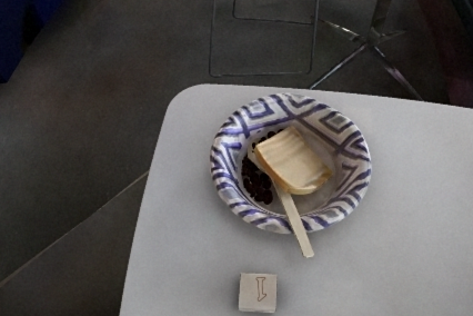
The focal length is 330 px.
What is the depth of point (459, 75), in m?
1.228
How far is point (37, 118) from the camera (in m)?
1.303
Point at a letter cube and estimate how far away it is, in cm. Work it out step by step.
Position in the image: (250, 298)
Edge pixels: (238, 291), (276, 293)
Apparent size = sqrt((276 - 238)**2 + (293 - 291)**2) = 38 px
True size ~ 3.0 cm
Depth = focal length * true size / apparent size = 330 * 3.0 / 38 = 26.1 cm
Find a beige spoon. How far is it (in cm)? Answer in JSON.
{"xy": [297, 229], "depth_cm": 26.2}
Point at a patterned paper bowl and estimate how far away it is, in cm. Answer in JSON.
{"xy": [267, 117], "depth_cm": 34.3}
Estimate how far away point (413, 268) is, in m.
0.283
